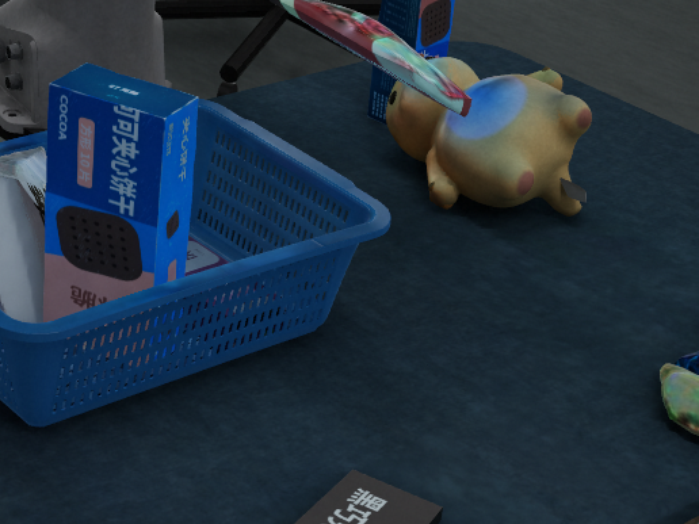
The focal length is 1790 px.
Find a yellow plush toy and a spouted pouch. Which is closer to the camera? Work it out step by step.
Yellow plush toy: pixel (542, 134), depth ≈ 155.9 cm
Spouted pouch: pixel (348, 34), depth ≈ 120.2 cm
Depths: 120.2 < 155.9
Closer: spouted pouch
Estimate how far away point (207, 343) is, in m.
1.318
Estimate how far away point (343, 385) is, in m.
1.345
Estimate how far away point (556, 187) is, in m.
1.598
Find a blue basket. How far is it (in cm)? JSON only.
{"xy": [38, 363], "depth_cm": 120.8}
